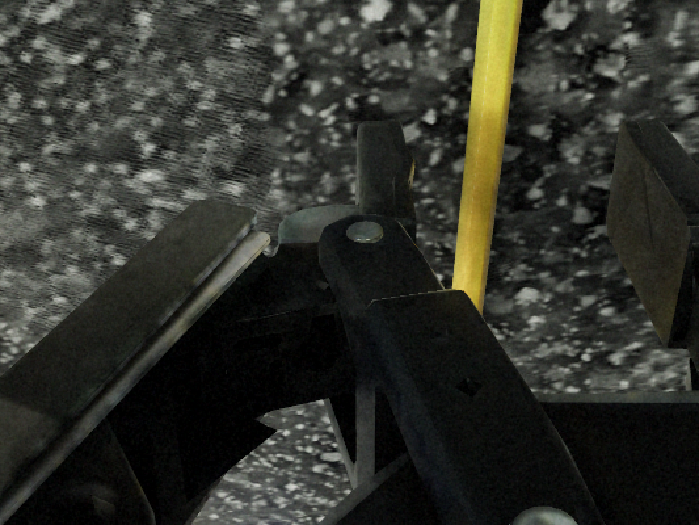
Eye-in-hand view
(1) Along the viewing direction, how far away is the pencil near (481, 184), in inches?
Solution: Close to 7.9 inches.
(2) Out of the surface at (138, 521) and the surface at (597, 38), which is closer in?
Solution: The nearer one is the surface at (138, 521).
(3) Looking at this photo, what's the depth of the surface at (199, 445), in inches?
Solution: Somewhere near 5.1 inches.
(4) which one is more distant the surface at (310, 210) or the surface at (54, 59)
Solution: The surface at (54, 59) is further away.
